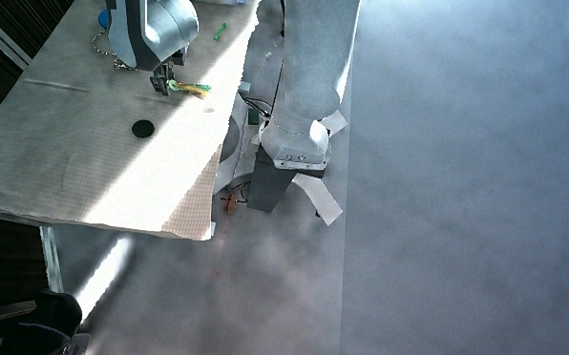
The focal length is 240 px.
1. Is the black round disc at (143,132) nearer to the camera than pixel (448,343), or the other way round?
black round disc at (143,132)
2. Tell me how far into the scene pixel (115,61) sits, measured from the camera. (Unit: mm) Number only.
746
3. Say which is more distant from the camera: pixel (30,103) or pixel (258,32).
pixel (258,32)
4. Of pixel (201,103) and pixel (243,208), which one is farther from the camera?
pixel (243,208)
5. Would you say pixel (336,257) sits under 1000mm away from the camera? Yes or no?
No.
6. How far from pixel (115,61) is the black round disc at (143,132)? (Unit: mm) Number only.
265
